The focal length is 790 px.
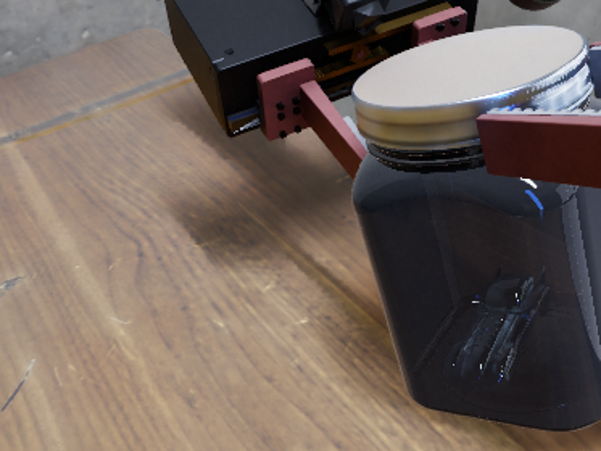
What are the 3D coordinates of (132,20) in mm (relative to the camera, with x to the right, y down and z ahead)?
(-204, -250, 955)

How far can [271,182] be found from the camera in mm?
537

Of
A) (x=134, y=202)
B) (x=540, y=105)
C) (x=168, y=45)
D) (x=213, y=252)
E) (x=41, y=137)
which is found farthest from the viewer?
(x=168, y=45)

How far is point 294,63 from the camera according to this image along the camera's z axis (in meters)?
0.366

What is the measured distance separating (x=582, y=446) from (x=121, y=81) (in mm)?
616

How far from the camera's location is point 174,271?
1.521 ft

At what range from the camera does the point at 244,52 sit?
0.368 metres

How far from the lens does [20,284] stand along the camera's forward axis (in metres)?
0.486

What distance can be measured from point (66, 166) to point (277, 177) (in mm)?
197

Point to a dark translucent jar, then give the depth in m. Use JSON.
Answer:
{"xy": [521, 263], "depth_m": 0.263}

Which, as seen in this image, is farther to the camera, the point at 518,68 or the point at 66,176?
the point at 66,176

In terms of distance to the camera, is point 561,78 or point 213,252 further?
point 213,252

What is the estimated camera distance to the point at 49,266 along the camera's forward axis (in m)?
0.498

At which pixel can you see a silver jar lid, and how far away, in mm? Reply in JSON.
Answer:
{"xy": [456, 79], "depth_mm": 271}

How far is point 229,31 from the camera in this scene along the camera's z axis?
37.9cm

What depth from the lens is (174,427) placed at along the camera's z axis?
13.81 inches

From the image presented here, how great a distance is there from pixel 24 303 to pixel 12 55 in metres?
0.530

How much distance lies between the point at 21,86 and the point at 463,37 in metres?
0.659

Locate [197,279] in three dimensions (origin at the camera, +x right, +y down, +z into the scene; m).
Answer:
(-0.059, 0.031, 0.451)
